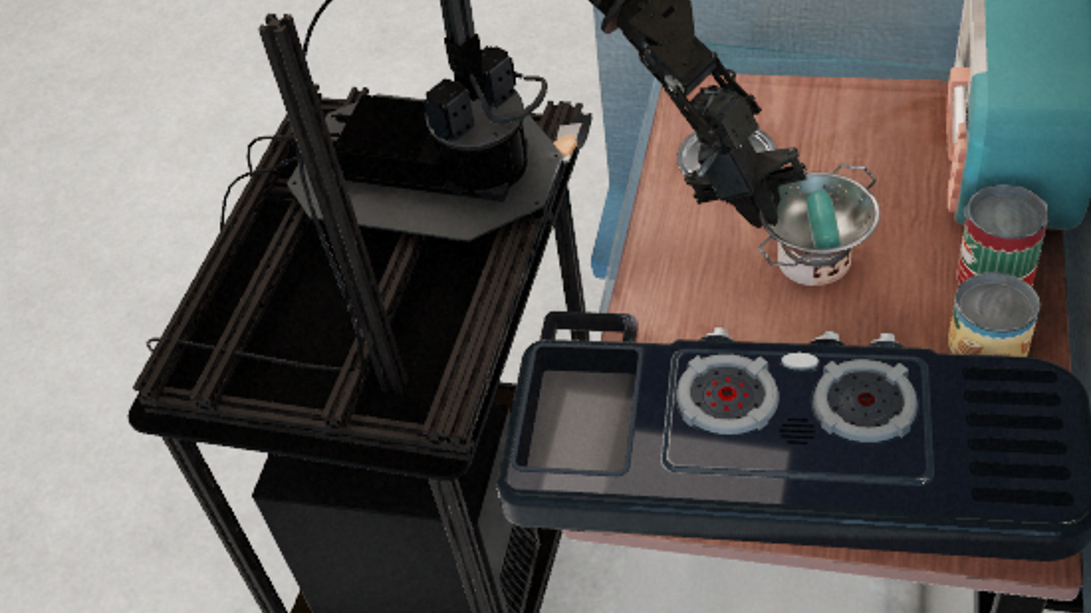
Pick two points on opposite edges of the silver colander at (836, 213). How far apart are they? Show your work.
True size ≈ 9.9 cm
Edge pixels: (770, 235), (876, 201)
Size in the image = √((876 − 770)² + (235 − 201)²) = 111 px
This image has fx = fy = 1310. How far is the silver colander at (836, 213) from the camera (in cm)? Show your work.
Depth = focal length × true size / size in the image = 1310 × 9.9 / 111 = 116.8 cm
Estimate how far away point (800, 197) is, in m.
1.161
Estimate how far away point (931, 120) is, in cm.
131.7
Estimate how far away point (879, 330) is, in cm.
115.2
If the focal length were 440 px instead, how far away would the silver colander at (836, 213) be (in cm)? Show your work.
Depth = focal length × true size / size in the image = 440 × 9.9 / 111 = 39.2 cm
